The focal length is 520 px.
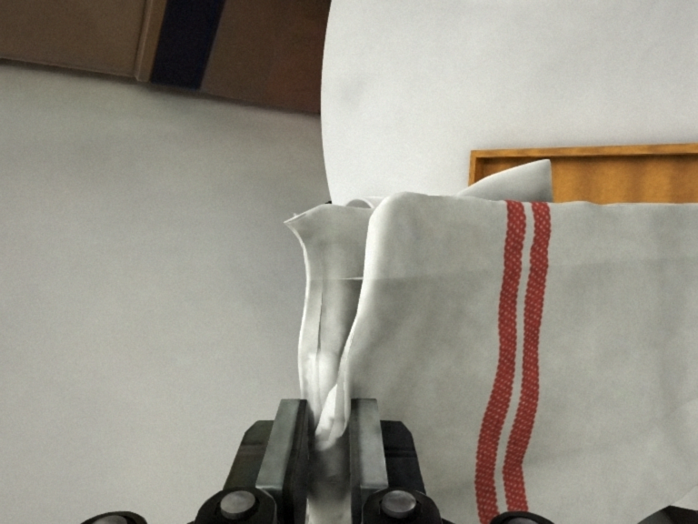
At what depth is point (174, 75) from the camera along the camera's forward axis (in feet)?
4.808

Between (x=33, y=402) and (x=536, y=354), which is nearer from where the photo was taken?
(x=536, y=354)

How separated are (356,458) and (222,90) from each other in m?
1.626

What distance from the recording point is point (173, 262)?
102.7 centimetres

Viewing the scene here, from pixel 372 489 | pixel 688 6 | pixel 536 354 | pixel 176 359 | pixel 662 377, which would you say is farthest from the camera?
pixel 176 359

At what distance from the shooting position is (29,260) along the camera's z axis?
0.885 m

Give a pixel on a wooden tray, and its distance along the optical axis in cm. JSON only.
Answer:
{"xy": [591, 150], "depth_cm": 50.3}

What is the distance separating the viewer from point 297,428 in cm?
10.9

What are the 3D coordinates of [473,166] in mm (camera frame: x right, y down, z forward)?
(145, -112, 606)

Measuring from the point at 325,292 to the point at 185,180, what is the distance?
1204 mm

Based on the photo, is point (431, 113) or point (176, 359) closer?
point (431, 113)

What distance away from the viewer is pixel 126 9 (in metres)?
1.320

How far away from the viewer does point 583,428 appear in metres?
0.206

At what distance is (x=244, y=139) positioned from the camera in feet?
4.998

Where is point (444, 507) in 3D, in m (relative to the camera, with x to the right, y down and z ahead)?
(0.032, 0.083, 0.176)

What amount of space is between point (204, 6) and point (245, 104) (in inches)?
14.29

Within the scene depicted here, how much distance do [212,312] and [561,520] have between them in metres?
0.845

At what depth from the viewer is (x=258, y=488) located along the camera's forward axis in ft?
0.296
